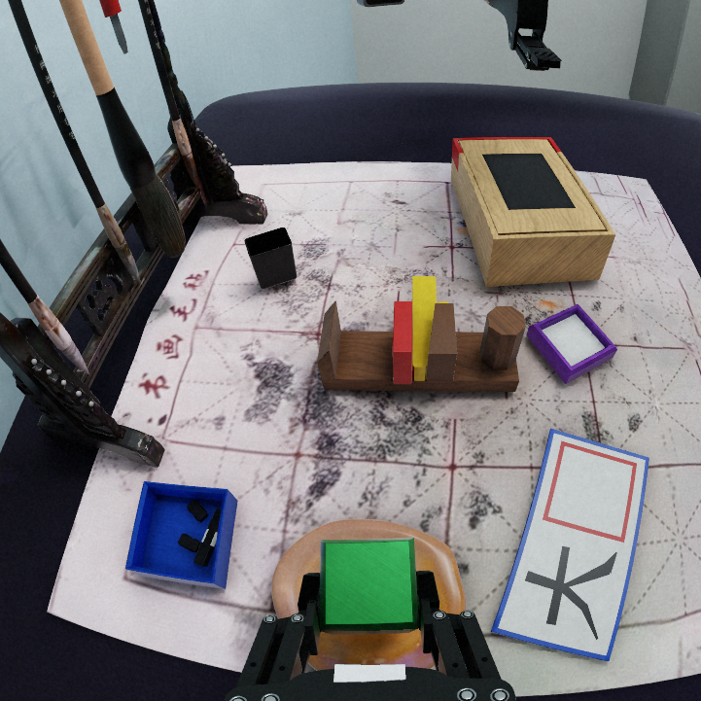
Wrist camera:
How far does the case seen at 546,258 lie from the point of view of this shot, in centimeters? 35.1 cm from the camera.
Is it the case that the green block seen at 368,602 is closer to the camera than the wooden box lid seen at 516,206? yep
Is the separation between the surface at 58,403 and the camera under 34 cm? yep
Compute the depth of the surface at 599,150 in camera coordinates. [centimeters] Maybe 50.5 cm.
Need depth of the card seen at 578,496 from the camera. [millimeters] Its depth is about 265 mm.
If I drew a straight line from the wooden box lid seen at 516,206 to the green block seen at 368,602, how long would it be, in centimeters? ~31.1 cm
